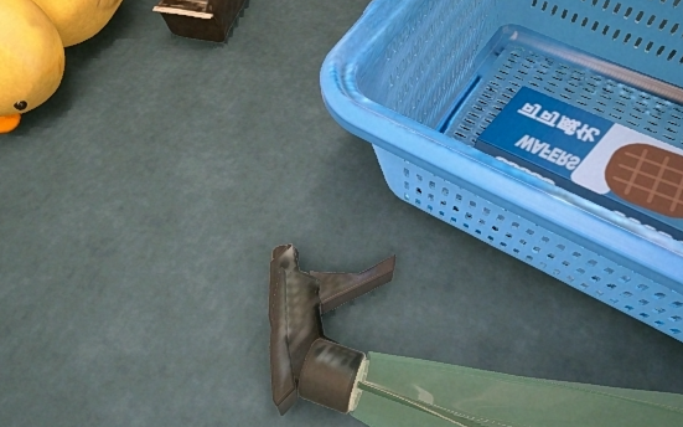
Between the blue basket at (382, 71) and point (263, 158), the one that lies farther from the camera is point (263, 158).
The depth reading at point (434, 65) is 30.1 centimetres.
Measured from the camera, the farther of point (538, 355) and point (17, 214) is point (17, 214).
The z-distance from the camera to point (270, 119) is 34.3 centimetres.
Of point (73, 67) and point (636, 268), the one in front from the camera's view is point (636, 268).
